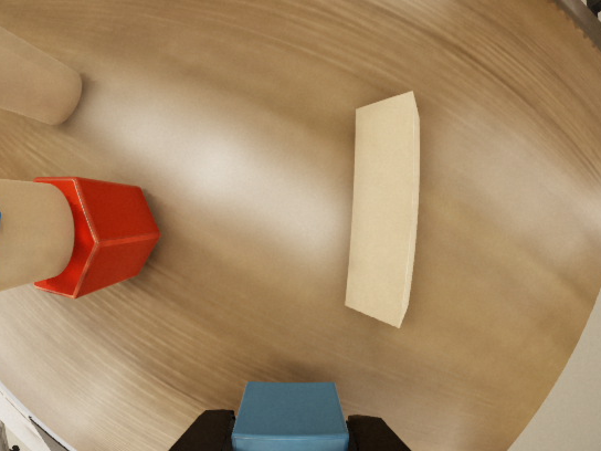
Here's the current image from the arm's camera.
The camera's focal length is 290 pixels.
distance from camera to the tall wooden cylinder @ (x=25, y=83) (cm)? Format: JSON
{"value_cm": 7}

distance from the wooden triangular prism @ (x=371, y=252) to the red hexagonal block @ (x=104, y=257) (cm)? Format: JSON
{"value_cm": 9}

The short wooden cylinder @ (x=29, y=230) or the wooden triangular prism @ (x=371, y=252): which one is nearer the camera? Format: JSON
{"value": "short wooden cylinder"}

